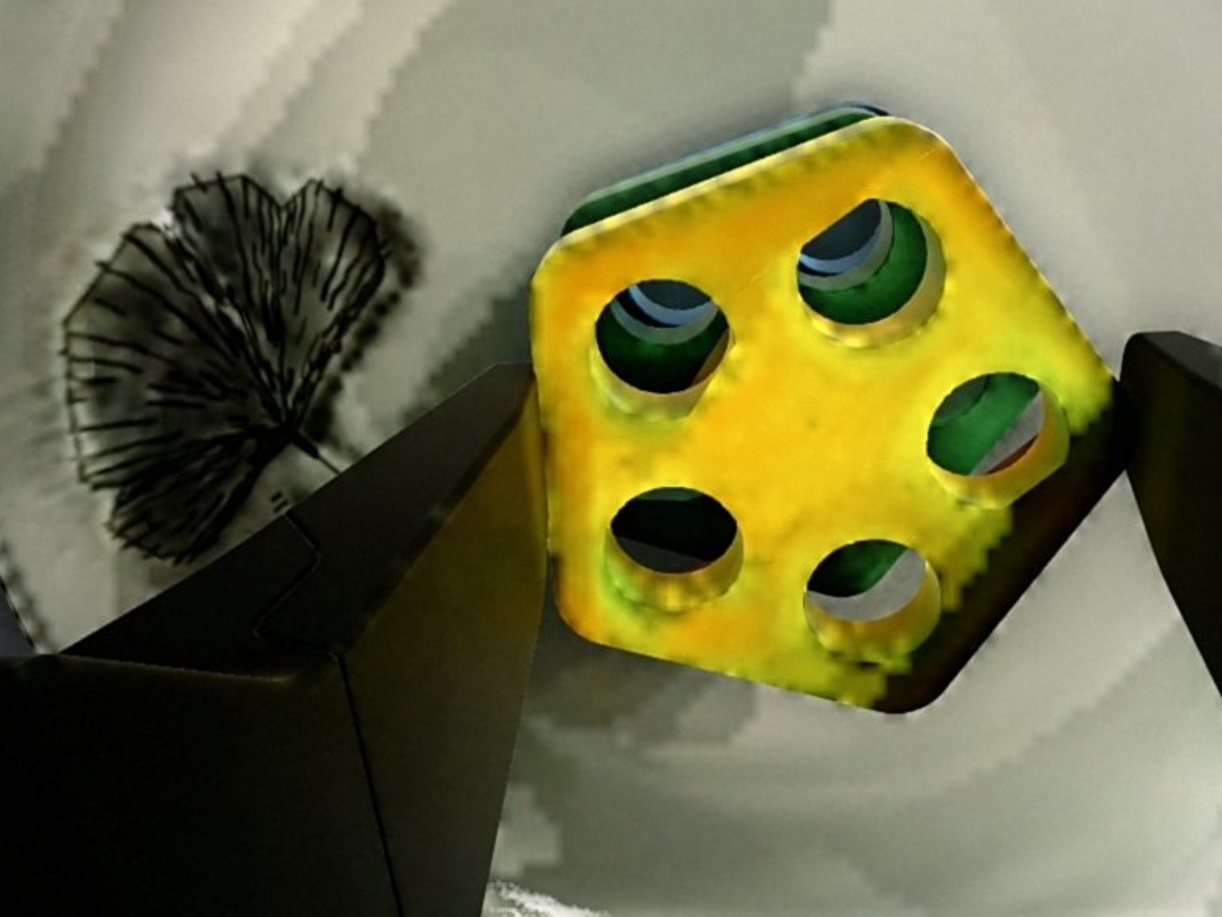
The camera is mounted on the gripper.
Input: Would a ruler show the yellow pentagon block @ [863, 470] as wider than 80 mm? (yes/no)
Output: no
